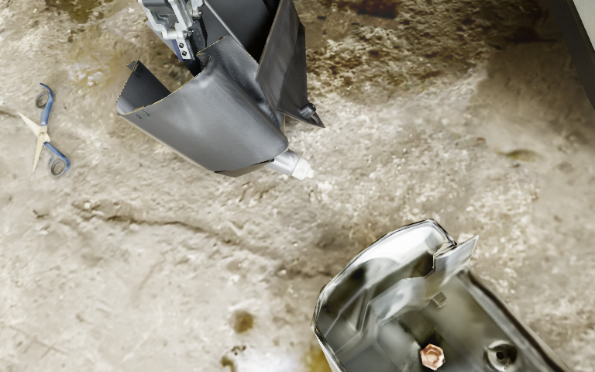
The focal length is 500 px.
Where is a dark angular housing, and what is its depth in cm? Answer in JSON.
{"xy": [249, 63], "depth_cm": 53.3}
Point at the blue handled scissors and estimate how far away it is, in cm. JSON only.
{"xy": [40, 142], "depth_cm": 78.1}
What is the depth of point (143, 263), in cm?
66.4
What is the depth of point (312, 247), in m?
0.63
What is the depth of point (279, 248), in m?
0.64
